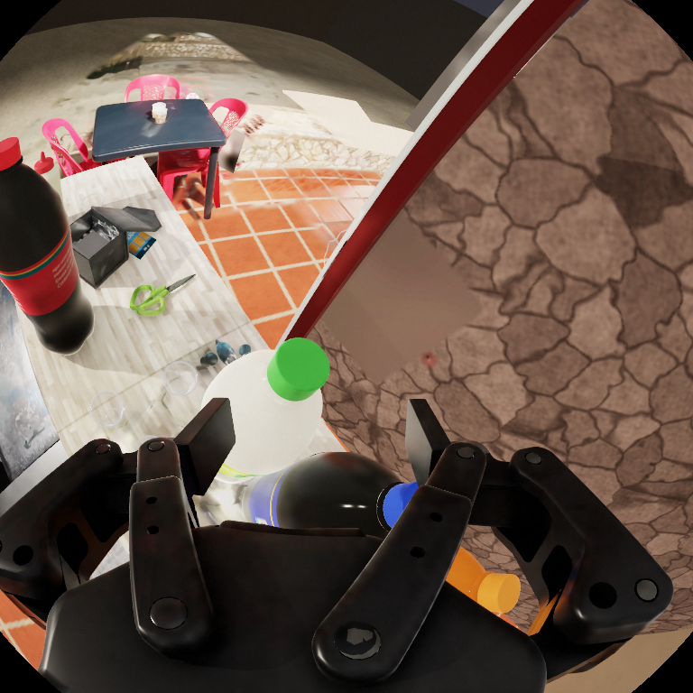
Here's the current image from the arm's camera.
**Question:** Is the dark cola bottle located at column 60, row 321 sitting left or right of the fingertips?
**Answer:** left

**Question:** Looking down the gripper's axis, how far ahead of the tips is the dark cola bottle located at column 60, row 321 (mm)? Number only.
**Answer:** 157

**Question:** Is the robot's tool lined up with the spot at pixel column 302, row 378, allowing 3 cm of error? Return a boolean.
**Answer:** true

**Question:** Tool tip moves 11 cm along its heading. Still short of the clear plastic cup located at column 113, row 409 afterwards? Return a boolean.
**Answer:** true

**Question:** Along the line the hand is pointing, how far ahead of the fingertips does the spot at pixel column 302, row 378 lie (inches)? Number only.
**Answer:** 1.0

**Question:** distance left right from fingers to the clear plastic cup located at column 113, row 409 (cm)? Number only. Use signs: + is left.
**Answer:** 32.6

